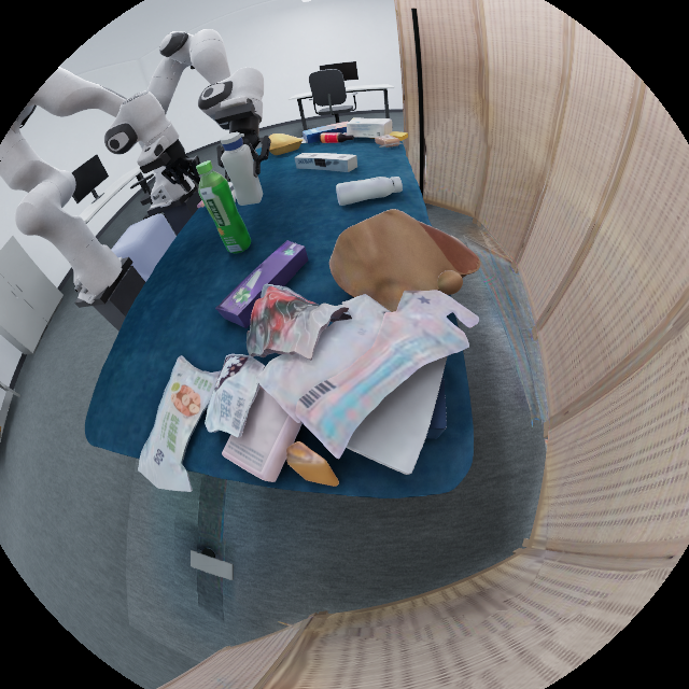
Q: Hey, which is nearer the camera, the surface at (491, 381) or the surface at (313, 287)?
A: The surface at (313, 287) is nearer.
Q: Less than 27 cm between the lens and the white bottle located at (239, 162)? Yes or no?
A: no
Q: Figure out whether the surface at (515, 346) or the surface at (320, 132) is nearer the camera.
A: I'd say the surface at (320, 132).
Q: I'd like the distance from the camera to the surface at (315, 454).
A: It's roughly 28.3 cm from the lens.
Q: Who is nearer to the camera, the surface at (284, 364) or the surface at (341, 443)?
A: Pretty sure it's the surface at (341, 443).
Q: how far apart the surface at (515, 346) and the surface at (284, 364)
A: approx 125.3 cm
